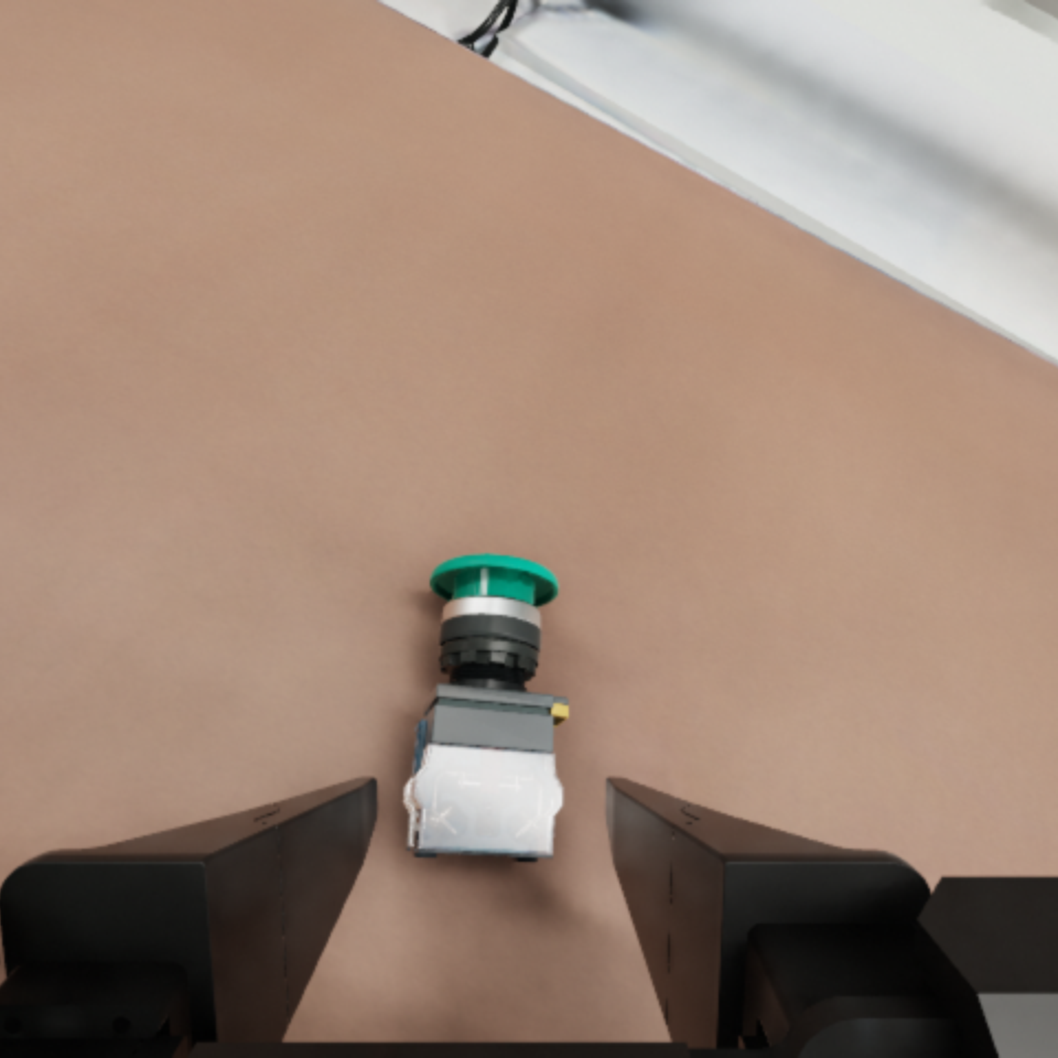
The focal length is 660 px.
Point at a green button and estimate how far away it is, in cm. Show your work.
Position in the image: (497, 754)
Endpoints: (479, 854), (498, 555)
Size in the image = sqrt((498 - 479)**2 + (854 - 555)**2) = 300 px
True size ~ 7.5 cm
Distance = focal length * true size / size in the image = 660 * 7.5 / 300 = 16.5 cm
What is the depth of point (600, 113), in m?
0.411
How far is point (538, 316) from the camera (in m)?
0.292
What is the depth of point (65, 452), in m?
0.207
